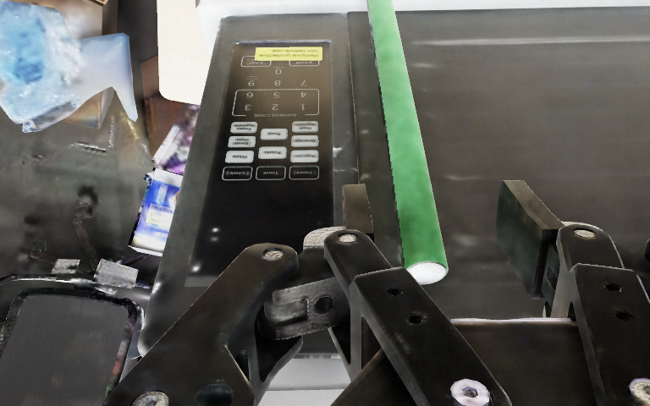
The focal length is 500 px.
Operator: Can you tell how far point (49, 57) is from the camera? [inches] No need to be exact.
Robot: 54 inches.
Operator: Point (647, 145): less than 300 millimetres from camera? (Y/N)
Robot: Y.
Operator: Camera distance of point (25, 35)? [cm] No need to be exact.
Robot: 132 centimetres.
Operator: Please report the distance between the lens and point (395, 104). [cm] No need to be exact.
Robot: 22 centimetres.
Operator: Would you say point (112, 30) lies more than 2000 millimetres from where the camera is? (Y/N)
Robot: N.
